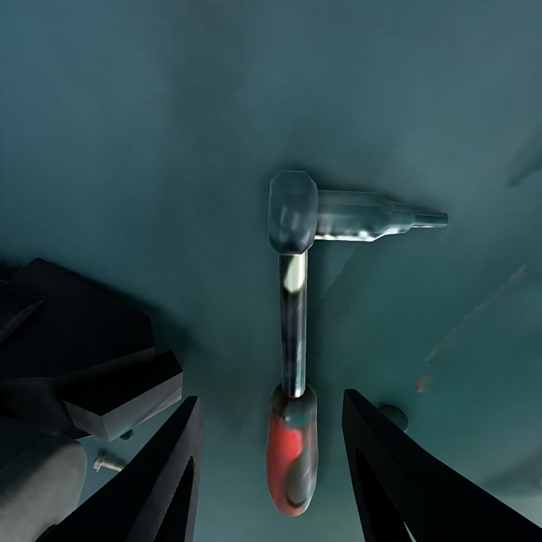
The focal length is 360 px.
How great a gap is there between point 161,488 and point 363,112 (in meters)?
0.117

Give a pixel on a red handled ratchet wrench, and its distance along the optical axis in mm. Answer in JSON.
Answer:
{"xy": [286, 461], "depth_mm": 181}

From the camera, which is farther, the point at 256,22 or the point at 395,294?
the point at 395,294

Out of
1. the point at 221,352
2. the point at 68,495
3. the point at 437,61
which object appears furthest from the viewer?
the point at 221,352

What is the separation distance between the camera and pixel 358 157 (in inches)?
4.96

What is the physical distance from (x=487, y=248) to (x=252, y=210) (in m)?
0.090

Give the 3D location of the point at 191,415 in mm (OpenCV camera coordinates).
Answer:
(-20, 36, 89)

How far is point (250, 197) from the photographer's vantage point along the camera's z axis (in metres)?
0.142

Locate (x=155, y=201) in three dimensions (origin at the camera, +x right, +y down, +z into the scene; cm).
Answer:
(-4.9, -2.9, 15.2)

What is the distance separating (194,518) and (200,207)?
107 millimetres

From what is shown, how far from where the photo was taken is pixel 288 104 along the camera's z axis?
122mm

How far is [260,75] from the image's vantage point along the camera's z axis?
0.119 metres

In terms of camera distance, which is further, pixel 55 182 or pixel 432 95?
pixel 55 182

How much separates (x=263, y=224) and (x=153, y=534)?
0.356 ft

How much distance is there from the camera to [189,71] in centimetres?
12.3

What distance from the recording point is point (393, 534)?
0.080 metres

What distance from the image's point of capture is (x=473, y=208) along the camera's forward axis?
127 millimetres

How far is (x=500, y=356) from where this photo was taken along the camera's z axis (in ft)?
0.511
